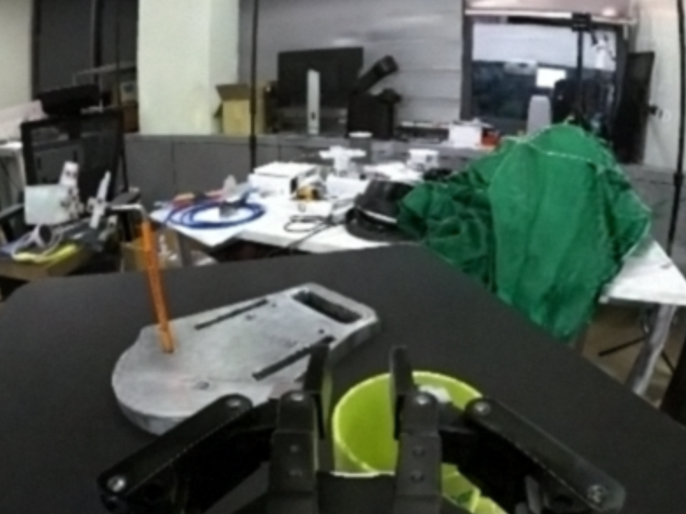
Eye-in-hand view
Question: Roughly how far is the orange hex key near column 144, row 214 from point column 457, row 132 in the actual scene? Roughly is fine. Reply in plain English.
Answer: Approximately 1.67 metres.

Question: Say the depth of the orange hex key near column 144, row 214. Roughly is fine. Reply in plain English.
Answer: That's 0.33 metres.

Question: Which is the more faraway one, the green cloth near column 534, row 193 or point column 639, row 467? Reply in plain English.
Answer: The green cloth near column 534, row 193, by depth.

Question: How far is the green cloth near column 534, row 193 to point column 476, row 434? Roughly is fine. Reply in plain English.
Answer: My estimate is 0.63 metres.

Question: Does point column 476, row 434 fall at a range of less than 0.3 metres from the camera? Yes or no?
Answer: Yes

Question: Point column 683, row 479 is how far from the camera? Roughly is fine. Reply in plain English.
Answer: Approximately 0.21 metres.

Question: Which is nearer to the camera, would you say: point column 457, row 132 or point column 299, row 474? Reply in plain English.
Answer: point column 299, row 474

